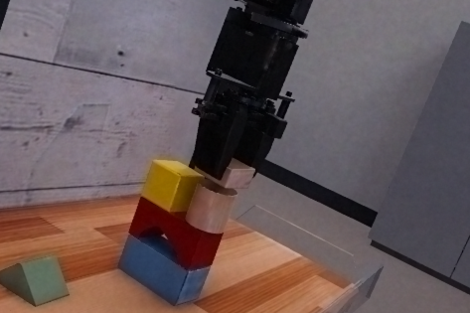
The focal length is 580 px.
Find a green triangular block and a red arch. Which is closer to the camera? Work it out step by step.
Green triangular block: pixel (38, 282), depth ~ 35.5 cm
Red arch: pixel (196, 247), depth ~ 40.2 cm
Compare the depths: 35.5 < 40.2
Answer: green triangular block
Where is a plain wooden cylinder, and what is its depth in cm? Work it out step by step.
Pixel: (203, 217)
Endpoints: (191, 199), (230, 214)
Span in the image = sqrt((230 - 191)**2 + (214 - 199)**2) = 42 px
Real span ~ 2.8 cm
Distance from the camera = focal length * real span / span in the image = 580 * 2.8 / 42 = 38.7 cm
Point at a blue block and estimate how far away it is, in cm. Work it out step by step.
Pixel: (171, 279)
Endpoints: (125, 244), (201, 291)
Span in the image = sqrt((201 - 125)**2 + (291 - 244)**2) = 89 px
Real span ~ 6.6 cm
Distance from the camera = focal length * real span / span in the image = 580 * 6.6 / 89 = 43.0 cm
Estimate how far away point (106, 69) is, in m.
0.500
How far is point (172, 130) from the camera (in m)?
0.622
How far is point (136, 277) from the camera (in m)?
0.427
